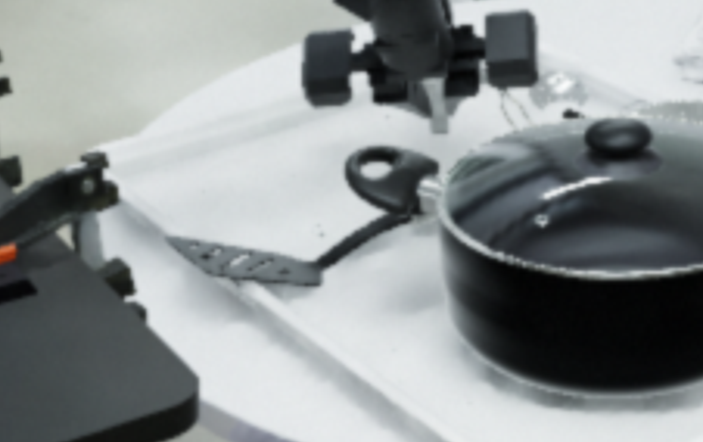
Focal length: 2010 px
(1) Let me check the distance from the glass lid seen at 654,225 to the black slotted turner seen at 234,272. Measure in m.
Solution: 0.32 m
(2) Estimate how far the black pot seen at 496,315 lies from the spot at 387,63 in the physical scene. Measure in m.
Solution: 0.33 m
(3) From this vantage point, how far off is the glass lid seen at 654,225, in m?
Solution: 1.27 m
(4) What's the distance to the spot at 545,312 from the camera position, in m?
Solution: 1.27 m
